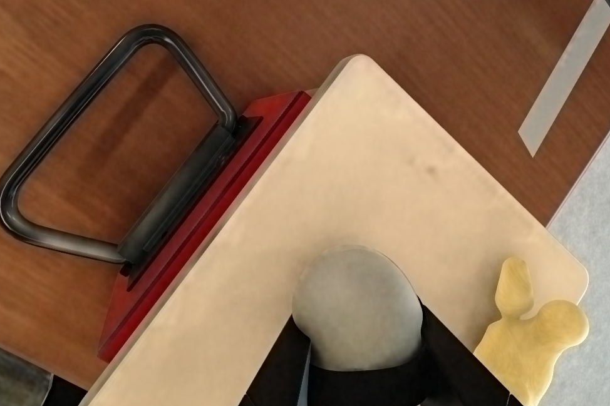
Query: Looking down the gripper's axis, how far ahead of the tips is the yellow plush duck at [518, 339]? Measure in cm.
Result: 2.1 centimeters along the approach axis.
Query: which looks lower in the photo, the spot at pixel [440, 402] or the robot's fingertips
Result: In the photo, the spot at pixel [440, 402] appears lower than the robot's fingertips.
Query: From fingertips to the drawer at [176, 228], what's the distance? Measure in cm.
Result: The gap is 7.9 centimeters.
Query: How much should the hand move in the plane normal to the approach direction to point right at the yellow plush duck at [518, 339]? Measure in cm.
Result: Move 6.2 centimeters to the right and 3.0 centimeters down.
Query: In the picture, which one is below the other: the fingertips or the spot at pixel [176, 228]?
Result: In the picture, the fingertips are below the spot at pixel [176, 228].
